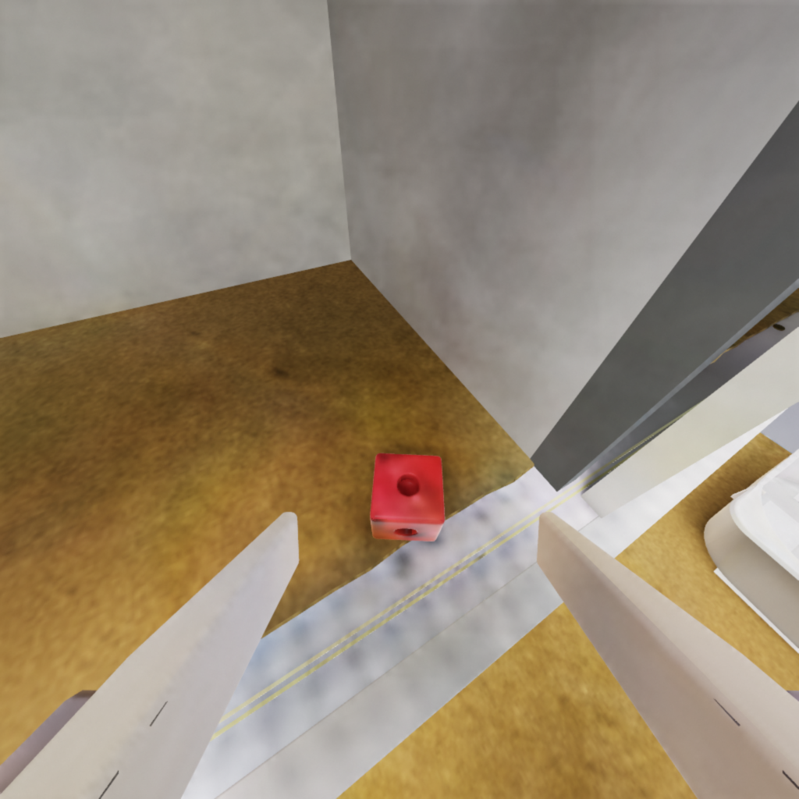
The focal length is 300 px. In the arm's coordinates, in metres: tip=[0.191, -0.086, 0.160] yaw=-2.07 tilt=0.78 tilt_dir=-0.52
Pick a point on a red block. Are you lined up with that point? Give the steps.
Red block: at (414, 505)
Going straight down, the gripper lands at: (408, 572)
Error right in the image ~ 0.001 m
Error up in the image ~ 0.022 m
Image right, in the arm's axes = (cos(yaw), sin(yaw)) = (cos(-2.07), sin(-2.07)) = (-0.479, -0.878)
Image up, in the arm's axes = (-sin(yaw), cos(yaw)) = (0.878, -0.479)
Move = error right * image right + error up * image up = 0.001 * (-0.479, -0.878) + 0.022 * (0.878, -0.479) = (0.019, -0.011) m
New position = tip + move = (0.191, -0.086) + (0.019, -0.011) = (0.210, -0.097) m
Length of the move = sqrt(0.019**2 + (-0.011)**2) = 0.022 m
Lined up (within 0.02 m)? 0.022 >= 0.02, so no
